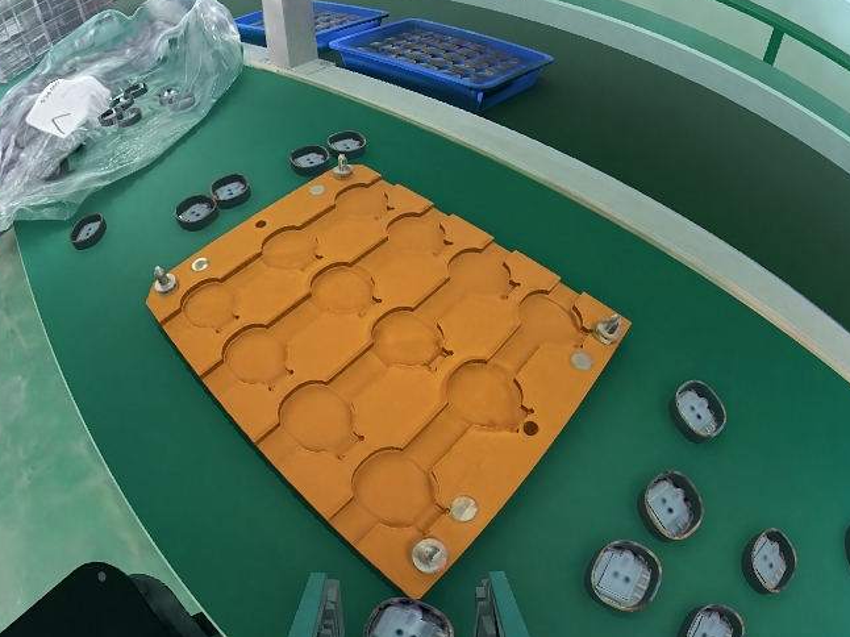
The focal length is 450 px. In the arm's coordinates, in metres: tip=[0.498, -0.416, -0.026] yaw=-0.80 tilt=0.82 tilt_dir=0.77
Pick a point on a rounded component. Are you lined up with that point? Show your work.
Rounded component: at (420, 624)
Going straight down, the gripper lands at: (406, 607)
Offset right in the picture: about 0.004 m
Offset up in the picture: about -0.006 m
Picture right, in the arm's axes = (cos(yaw), sin(yaw)) = (cos(-0.80), sin(-0.80)) = (0.697, -0.717)
Picture up, in the arm's axes = (-sin(yaw), cos(yaw)) = (0.717, 0.697)
Move = offset right * picture right + offset up * picture up = 0.004 * (0.697, -0.717) + (-0.006) * (0.717, 0.697) = (-0.002, -0.007) m
Target = tip + move = (0.498, -0.416) + (-0.002, -0.007) = (0.496, -0.423) m
Length of the move = sqrt((-0.002)^2 + (-0.007)^2) = 0.007 m
Lined up (within 0.02 m)? 0.007 < 0.02, so yes
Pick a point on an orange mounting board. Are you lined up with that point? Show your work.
Orange mounting board: at (358, 298)
Going straight down, the gripper lands at: (406, 607)
Offset right in the picture: about -0.021 m
Offset up in the picture: about 0.129 m
Picture right, in the arm's axes = (cos(yaw), sin(yaw)) = (cos(-0.80), sin(-0.80)) = (0.697, -0.717)
Picture up, in the arm's axes = (-sin(yaw), cos(yaw)) = (0.717, 0.697)
Move = offset right * picture right + offset up * picture up = -0.021 * (0.697, -0.717) + 0.129 * (0.717, 0.697) = (0.078, 0.105) m
Target = tip + move = (0.498, -0.416) + (0.078, 0.105) = (0.576, -0.311) m
Length of the move = sqrt(0.078^2 + 0.105^2) = 0.131 m
Lined up (within 0.02 m)? 0.131 >= 0.02, so no
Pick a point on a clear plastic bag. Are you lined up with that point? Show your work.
Clear plastic bag: at (66, 166)
Going straight down, the gripper lands at: (406, 607)
Offset right in the picture: about -0.292 m
Offset up in the picture: about 0.281 m
Picture right, in the arm's axes = (cos(yaw), sin(yaw)) = (cos(-0.80), sin(-0.80)) = (0.697, -0.717)
Picture up, in the arm's axes = (-sin(yaw), cos(yaw)) = (0.717, 0.697)
Move = offset right * picture right + offset up * picture up = -0.292 * (0.697, -0.717) + 0.281 * (0.717, 0.697) = (-0.002, 0.405) m
Target = tip + move = (0.498, -0.416) + (-0.002, 0.405) = (0.496, -0.011) m
Length of the move = sqrt((-0.002)^2 + 0.405^2) = 0.405 m
Lined up (within 0.02 m)? 0.405 >= 0.02, so no
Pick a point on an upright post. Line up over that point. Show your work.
Upright post: at (294, 24)
Going straight down, the gripper lands at: (406, 607)
Offset right in the picture: about -0.102 m
Offset up in the picture: about 0.432 m
Picture right, in the arm's axes = (cos(yaw), sin(yaw)) = (cos(-0.80), sin(-0.80)) = (0.697, -0.717)
Picture up, in the arm's axes = (-sin(yaw), cos(yaw)) = (0.717, 0.697)
Move = offset right * picture right + offset up * picture up = -0.102 * (0.697, -0.717) + 0.432 * (0.717, 0.697) = (0.239, 0.374) m
Target = tip + move = (0.498, -0.416) + (0.239, 0.374) = (0.737, -0.042) m
Length of the move = sqrt(0.239^2 + 0.374^2) = 0.444 m
Lined up to begin with (within 0.02 m)? 0.444 >= 0.02, so no
